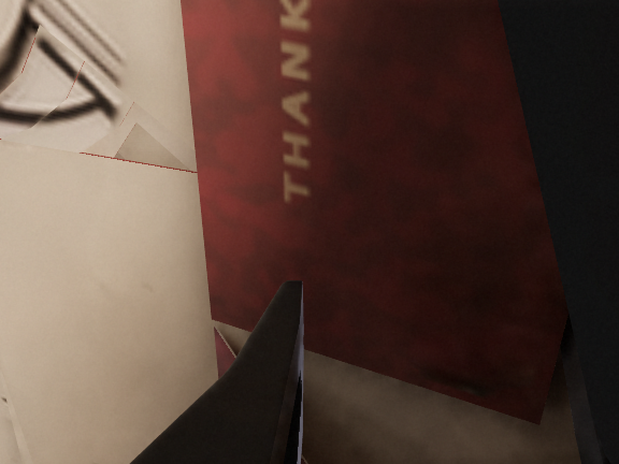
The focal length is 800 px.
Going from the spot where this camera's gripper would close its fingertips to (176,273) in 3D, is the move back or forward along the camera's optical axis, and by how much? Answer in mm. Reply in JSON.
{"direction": "forward", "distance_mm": 39}

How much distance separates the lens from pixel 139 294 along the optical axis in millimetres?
182

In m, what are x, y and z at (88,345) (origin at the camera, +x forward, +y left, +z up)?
(0.199, 0.055, -0.028)

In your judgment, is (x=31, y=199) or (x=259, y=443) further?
(x=31, y=199)

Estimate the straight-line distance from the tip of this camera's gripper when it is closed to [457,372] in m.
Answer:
0.019

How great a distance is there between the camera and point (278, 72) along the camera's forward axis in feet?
0.421

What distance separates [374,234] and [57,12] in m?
0.070

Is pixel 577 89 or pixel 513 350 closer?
pixel 577 89

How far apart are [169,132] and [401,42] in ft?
0.187

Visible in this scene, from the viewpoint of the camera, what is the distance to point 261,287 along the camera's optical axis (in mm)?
158

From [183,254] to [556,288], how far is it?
0.259 feet

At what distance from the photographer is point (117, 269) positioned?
0.589ft

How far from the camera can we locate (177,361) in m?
0.192

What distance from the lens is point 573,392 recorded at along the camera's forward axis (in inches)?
5.14

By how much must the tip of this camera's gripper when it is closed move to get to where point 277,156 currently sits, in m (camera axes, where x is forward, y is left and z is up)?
(0.003, 0.027, 0.026)

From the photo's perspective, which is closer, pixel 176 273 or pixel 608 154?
pixel 608 154

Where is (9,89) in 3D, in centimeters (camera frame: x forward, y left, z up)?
(15.8, 5.9, 2.8)

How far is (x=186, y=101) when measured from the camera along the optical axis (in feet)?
0.482

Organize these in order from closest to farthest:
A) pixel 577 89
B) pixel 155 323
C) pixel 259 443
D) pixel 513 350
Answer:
pixel 577 89, pixel 259 443, pixel 513 350, pixel 155 323

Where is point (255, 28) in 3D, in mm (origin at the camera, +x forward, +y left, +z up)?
(126, 9, 32)

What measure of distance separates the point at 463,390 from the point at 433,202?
0.135 feet

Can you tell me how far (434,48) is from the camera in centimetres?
11.5

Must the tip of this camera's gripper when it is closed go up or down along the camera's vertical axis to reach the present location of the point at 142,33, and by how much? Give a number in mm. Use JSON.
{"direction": "up", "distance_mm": 48}

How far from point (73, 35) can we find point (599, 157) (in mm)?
136

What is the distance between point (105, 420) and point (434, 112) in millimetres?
139

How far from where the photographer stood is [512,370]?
14.2 cm

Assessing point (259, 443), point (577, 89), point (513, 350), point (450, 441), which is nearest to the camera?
point (577, 89)
